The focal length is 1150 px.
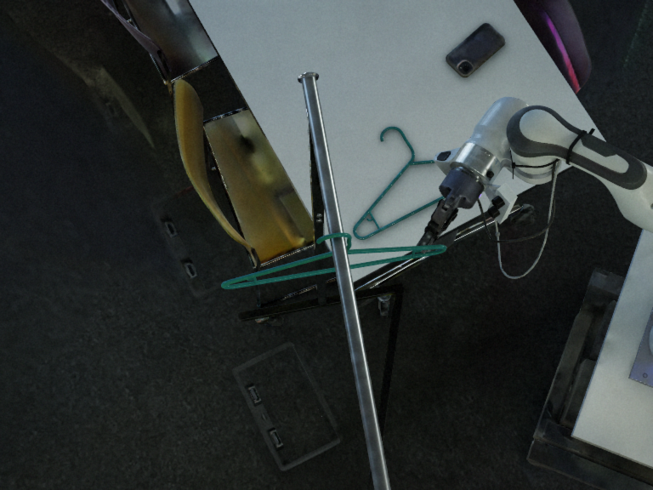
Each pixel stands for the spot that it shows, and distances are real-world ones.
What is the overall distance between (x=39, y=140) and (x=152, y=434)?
1.019m

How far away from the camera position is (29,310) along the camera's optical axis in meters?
3.538

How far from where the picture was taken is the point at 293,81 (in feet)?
9.673

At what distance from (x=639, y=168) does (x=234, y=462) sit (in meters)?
1.781

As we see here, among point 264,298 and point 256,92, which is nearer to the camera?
point 256,92

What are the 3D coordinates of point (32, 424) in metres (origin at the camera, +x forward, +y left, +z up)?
(3.440, 0.879, -0.538)

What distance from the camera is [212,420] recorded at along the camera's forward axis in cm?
344.2

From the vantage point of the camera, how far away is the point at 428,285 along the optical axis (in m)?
3.556

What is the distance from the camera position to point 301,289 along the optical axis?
139.49 inches

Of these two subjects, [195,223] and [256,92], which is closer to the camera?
[256,92]

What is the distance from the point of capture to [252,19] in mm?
2997

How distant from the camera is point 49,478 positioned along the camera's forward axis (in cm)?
339.6

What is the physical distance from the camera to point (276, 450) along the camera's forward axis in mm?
3414

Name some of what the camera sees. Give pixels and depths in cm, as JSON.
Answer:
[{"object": "black smartphone", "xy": [481, 39], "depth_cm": 296.9}, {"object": "metal clothing rack", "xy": [350, 295], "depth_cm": 190.2}, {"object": "green clothing hanger", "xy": [360, 238], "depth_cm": 282.3}]

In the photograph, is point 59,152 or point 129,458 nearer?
point 129,458

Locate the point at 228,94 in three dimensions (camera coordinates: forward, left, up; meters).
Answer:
(3.736, 0.319, 0.490)

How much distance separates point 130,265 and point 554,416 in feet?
4.469

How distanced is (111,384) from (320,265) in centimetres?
89.5
